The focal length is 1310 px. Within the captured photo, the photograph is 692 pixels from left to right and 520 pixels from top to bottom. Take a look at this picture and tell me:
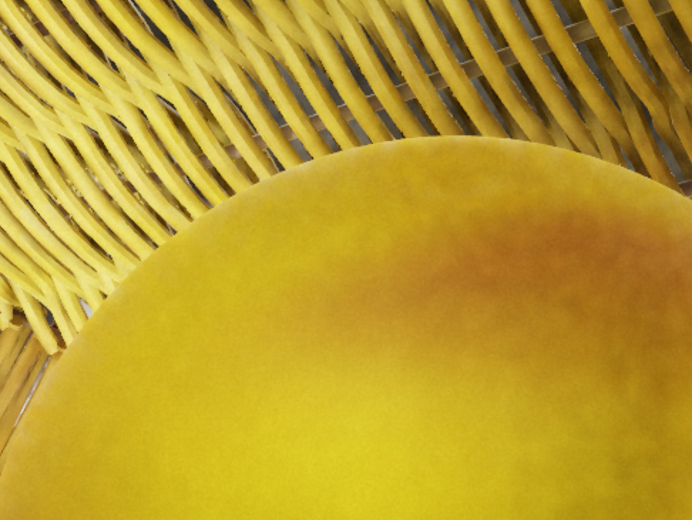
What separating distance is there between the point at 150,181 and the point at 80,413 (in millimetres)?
143

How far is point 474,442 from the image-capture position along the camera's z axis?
0.074m

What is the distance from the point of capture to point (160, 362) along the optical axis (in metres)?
0.083

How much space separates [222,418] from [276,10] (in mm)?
124

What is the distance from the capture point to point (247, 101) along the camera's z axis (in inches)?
8.16

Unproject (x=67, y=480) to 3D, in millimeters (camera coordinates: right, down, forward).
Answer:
(-17, 14, 84)

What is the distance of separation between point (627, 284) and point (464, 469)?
0.057 ft

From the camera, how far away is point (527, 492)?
7.2 centimetres

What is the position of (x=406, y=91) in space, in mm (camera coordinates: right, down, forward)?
(9, -25, 200)

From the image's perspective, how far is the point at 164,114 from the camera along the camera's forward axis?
21.6 centimetres

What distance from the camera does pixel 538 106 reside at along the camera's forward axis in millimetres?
195

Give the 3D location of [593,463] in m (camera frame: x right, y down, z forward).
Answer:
(0.014, 0.012, 0.073)

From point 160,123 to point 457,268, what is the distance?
14.2 centimetres

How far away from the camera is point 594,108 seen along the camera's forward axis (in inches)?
7.41

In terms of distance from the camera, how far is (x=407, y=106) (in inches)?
7.88

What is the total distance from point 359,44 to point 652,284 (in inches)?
4.62

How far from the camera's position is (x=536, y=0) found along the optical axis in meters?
0.178
